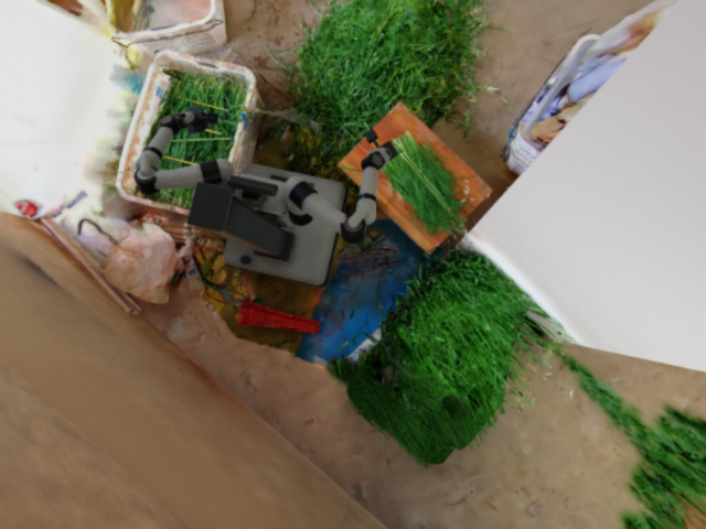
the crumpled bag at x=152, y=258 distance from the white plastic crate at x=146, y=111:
0.68 m
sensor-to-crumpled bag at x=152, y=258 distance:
3.07 m
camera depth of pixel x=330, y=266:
2.96 m
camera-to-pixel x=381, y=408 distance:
2.87 m
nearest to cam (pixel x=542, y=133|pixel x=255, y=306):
Pixel x=542, y=133
